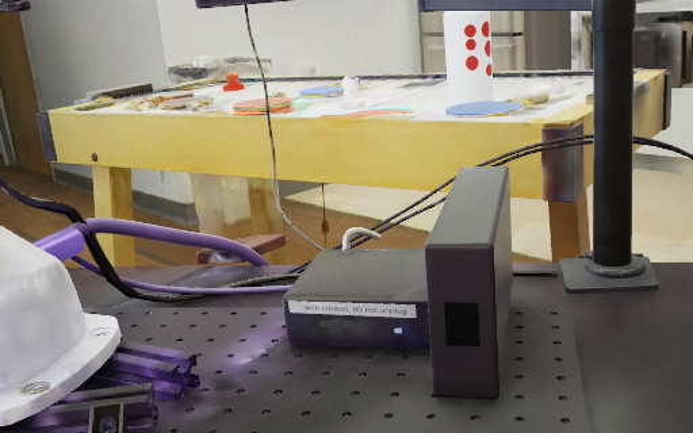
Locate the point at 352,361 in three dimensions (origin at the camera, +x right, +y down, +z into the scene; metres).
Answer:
(0.004, 0.100, 0.548)

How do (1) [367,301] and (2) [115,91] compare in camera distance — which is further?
(2) [115,91]

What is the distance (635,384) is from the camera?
20.09 inches

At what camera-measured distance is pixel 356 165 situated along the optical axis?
169.7 cm

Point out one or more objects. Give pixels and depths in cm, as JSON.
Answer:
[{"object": "small computer", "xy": [386, 313], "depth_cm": 55.1}]

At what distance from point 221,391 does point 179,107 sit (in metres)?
1.630

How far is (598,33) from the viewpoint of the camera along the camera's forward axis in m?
0.639

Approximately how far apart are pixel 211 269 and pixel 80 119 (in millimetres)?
1547

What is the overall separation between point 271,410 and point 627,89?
15.10 inches

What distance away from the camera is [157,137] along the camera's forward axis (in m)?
2.032

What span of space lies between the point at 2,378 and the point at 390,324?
24.9 centimetres

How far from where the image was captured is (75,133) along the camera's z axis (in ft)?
7.293

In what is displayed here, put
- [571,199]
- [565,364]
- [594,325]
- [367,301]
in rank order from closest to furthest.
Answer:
[565,364] → [367,301] → [594,325] → [571,199]

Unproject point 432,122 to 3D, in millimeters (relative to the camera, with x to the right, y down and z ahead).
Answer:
(169, -184, 1562)

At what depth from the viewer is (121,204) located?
2.242 metres

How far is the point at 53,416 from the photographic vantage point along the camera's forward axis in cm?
46.4

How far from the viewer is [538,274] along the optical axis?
0.703 metres

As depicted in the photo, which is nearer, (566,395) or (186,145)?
(566,395)
